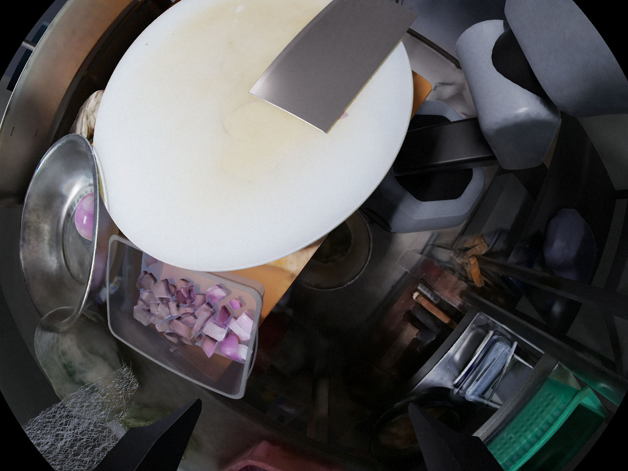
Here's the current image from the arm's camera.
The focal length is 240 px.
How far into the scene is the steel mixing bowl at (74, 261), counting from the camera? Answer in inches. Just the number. 12.0
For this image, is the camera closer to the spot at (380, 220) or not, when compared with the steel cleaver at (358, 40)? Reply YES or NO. NO
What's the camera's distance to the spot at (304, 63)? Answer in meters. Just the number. 0.199
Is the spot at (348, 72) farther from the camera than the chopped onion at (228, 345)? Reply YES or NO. NO
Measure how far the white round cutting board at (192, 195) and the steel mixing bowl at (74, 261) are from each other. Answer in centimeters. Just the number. 37.1
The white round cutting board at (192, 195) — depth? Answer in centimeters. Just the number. 21.7
